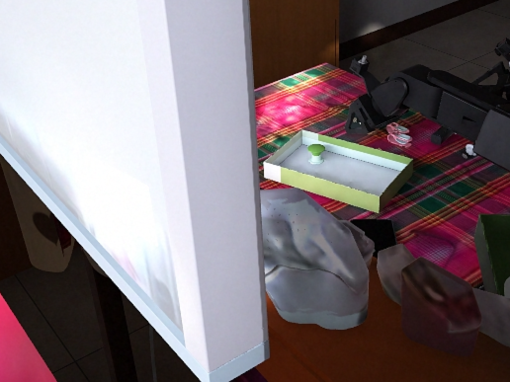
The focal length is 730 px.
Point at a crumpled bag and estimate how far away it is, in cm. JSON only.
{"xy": [306, 262], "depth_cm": 74.4}
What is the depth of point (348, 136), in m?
1.57
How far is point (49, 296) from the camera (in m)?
2.35
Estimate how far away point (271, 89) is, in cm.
180.2
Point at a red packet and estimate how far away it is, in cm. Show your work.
Position in the image: (432, 298)
Edge pixels: (401, 293), (481, 320)
Size in pixels = √((481 - 401)² + (320 - 293)²) = 84 px
Real size ≈ 7.8 cm
Distance = focal length × real size / size in pixels = 730 × 7.8 / 84 = 67.8 cm
